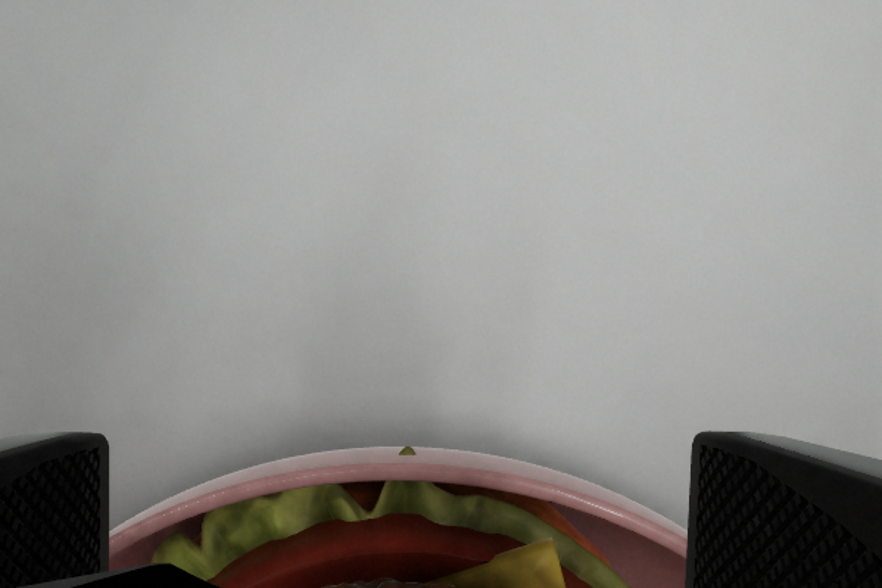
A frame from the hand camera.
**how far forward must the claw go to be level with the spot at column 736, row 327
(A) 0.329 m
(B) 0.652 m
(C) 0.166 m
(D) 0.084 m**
D

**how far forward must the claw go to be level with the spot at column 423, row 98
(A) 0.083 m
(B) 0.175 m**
A

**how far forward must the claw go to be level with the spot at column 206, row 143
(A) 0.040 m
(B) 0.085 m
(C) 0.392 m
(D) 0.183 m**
B

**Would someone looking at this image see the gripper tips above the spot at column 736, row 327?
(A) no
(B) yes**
A

